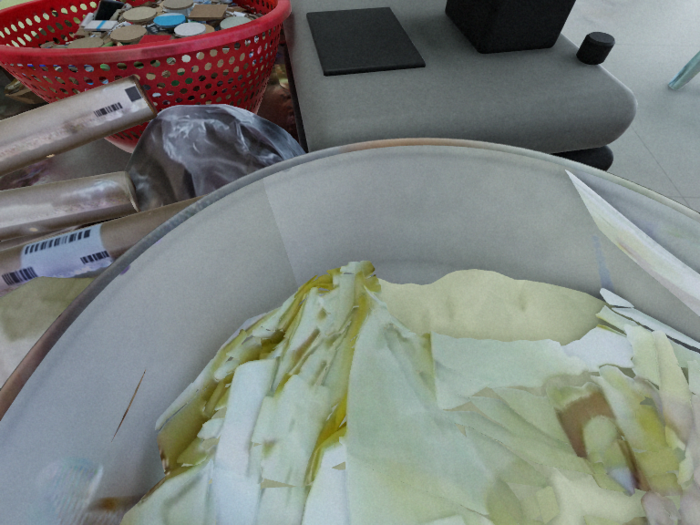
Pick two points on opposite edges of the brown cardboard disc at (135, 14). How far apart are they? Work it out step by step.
Physical size ~ 6.2 cm
Edges: (123, 16), (157, 11)
Size in pixels = sqrt((157 - 123)**2 + (16 - 11)**2) = 34 px
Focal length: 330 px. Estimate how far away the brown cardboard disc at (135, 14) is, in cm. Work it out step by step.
Distance = focal length * physical size / size in pixels = 330 * 6.2 / 34 = 60.2 cm
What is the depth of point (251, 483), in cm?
26.3
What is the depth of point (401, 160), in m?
0.35
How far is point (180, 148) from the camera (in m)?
0.42
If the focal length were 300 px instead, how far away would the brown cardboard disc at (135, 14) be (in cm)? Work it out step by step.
Distance = focal length * physical size / size in pixels = 300 * 6.2 / 34 = 54.7 cm
